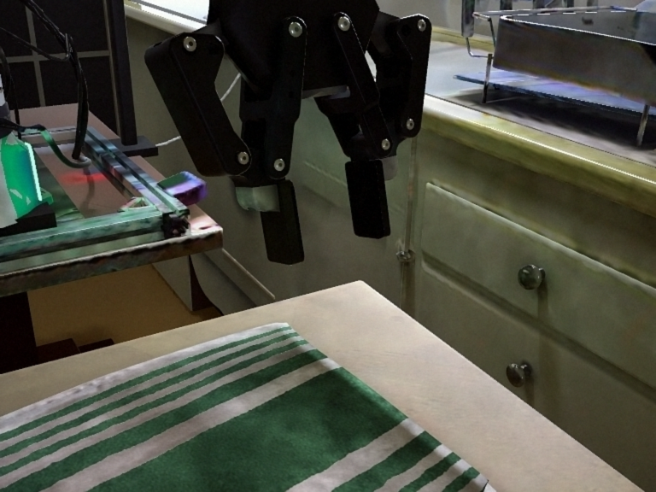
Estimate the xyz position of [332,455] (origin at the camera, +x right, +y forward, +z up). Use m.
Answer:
(0.002, 0.318, -0.094)

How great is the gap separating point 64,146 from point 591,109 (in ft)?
2.98

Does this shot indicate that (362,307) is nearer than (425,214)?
Yes

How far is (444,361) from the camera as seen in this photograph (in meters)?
0.40

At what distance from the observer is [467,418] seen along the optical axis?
354mm

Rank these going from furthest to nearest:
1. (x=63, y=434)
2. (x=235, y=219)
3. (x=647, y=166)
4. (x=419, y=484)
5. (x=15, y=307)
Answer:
1. (x=235, y=219)
2. (x=15, y=307)
3. (x=647, y=166)
4. (x=63, y=434)
5. (x=419, y=484)

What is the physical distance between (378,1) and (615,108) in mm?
1206

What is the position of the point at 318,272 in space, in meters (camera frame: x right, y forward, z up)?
(-0.019, 1.361, -0.050)

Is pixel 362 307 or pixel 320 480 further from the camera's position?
pixel 362 307

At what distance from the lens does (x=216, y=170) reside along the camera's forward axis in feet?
0.96

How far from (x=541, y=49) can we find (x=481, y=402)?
664mm

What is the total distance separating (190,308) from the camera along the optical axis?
2.17 metres

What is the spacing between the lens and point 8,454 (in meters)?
0.32

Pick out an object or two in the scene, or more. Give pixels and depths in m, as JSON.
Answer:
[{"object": "kitchen drawer", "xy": [595, 315], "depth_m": 0.804}, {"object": "dish rack", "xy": [558, 45], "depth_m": 0.884}]

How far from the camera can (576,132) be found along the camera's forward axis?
34.43 inches

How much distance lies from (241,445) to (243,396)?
0.120ft

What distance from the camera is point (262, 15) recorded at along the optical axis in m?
0.29

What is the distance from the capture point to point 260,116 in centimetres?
30.4
